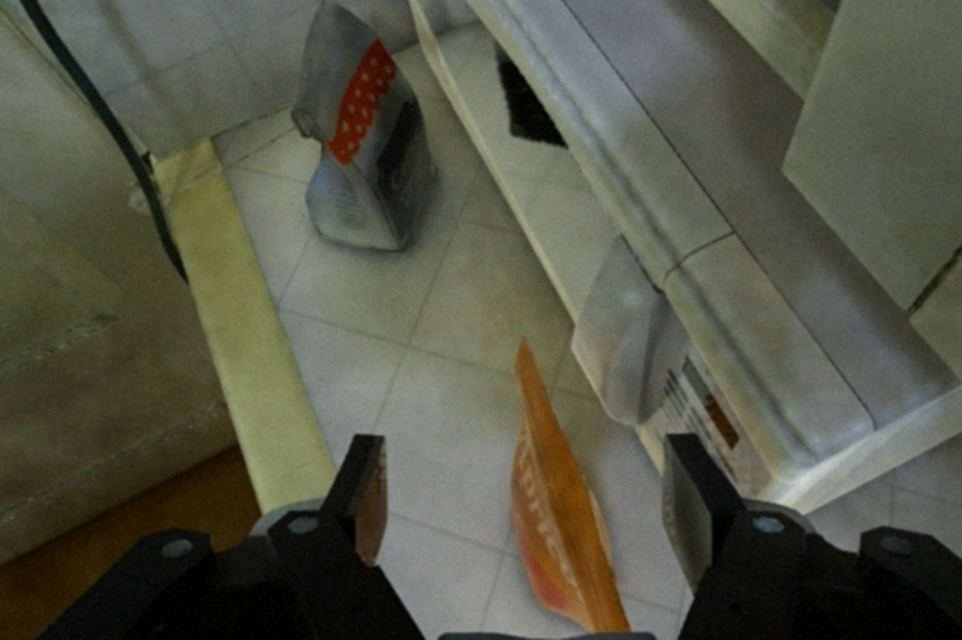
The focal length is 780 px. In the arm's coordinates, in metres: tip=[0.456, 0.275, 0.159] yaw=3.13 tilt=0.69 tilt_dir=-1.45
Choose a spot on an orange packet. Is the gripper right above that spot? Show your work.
Orange packet: pixel (548, 551)
Spot straight below the gripper: (563, 576)
Gap right in the picture ≈ -0.007 m
Gap up in the picture ≈ 0.011 m
Picture right, in the arm's axes = (cos(yaw), sin(yaw)) = (cos(3.13), sin(3.13)) = (-1.000, 0.012)
Picture up, in the arm's axes = (-sin(yaw), cos(yaw)) = (-0.012, -1.000)
Move = gap right * picture right + gap up * picture up = -0.007 * (-1.000, 0.012) + 0.011 * (-0.012, -1.000) = (0.007, -0.011) m
New position = tip + move = (0.456, 0.275) + (0.007, -0.011) = (0.463, 0.264) m
Length of the move = sqrt(0.007^2 + (-0.011)^2) = 0.013 m
Lined up (within 0.02 m)? 0.013 < 0.02, so yes
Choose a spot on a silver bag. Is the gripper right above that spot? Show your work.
Silver bag: pixel (339, 63)
Spot straight below the gripper: (563, 576)
Gap right in the picture ≈ -0.124 m
Gap up in the picture ≈ 0.287 m
Picture right, in the arm's axes = (cos(yaw), sin(yaw)) = (cos(3.13), sin(3.13)) = (-1.000, 0.012)
Picture up, in the arm's axes = (-sin(yaw), cos(yaw)) = (-0.012, -1.000)
Move = gap right * picture right + gap up * picture up = -0.124 * (-1.000, 0.012) + 0.287 * (-0.012, -1.000) = (0.121, -0.288) m
New position = tip + move = (0.456, 0.275) + (0.121, -0.288) = (0.577, -0.013) m
Length of the move = sqrt(0.121^2 + (-0.288)^2) = 0.312 m
Lined up (within 0.02 m)? 0.312 >= 0.02, so no
